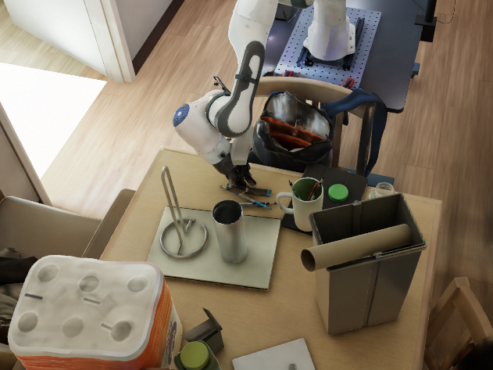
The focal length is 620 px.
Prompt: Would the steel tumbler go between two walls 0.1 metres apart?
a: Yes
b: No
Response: a

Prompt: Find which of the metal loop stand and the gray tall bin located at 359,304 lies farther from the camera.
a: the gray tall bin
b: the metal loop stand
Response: b

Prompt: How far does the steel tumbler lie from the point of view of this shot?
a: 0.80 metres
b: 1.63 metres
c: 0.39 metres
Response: b

